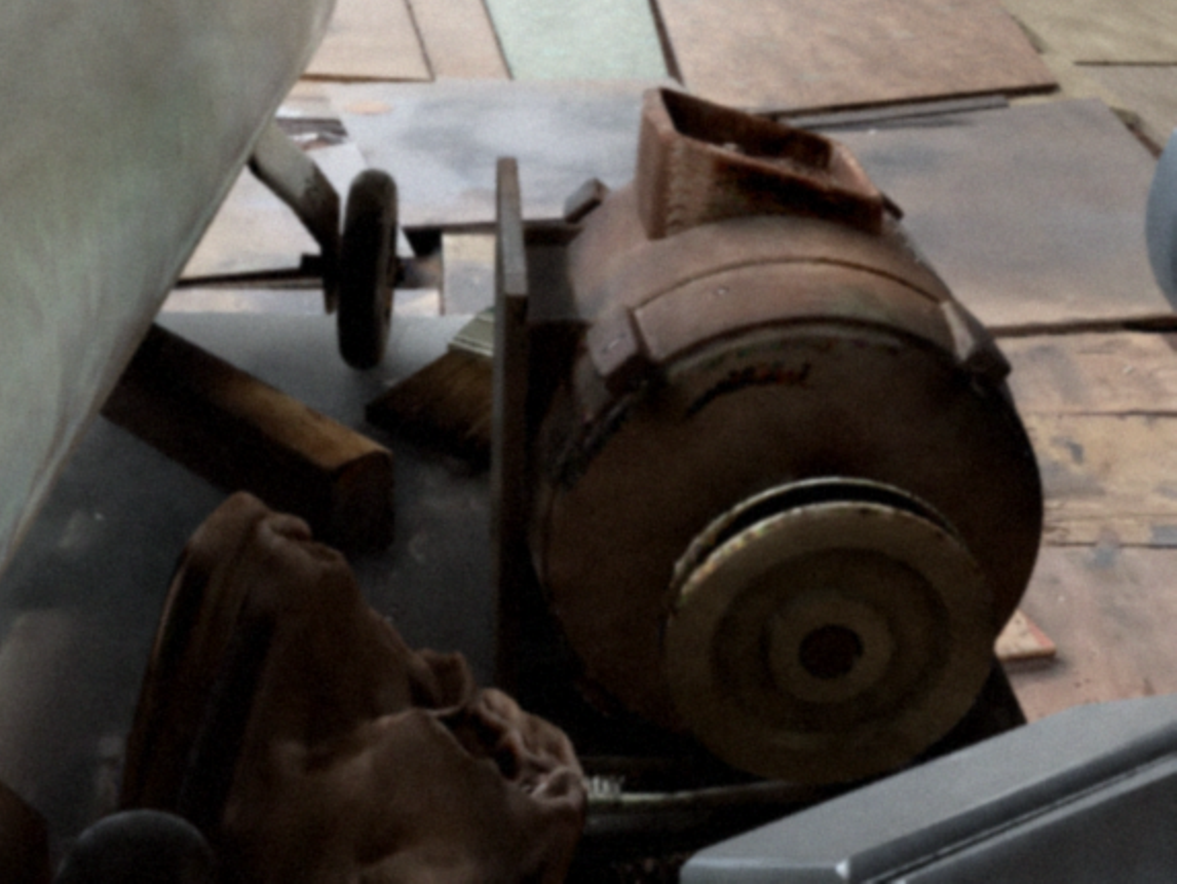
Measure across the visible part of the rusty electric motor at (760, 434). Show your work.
Physical size ~ 17.9 cm
Edge pixels: (491, 430), (1030, 440)
Apparent size = sqrt((1030 - 491)**2 + (440 - 430)**2) = 539 px
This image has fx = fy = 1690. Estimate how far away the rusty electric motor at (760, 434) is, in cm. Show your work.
Depth = focal length * physical size / apparent size = 1690 * 17.9 / 539 = 56.1 cm
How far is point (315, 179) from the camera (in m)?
0.887
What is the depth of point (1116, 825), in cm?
9.7
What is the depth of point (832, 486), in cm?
51.2
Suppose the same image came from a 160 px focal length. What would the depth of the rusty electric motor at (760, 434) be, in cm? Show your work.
Depth = focal length * physical size / apparent size = 160 * 17.9 / 539 = 5.3 cm
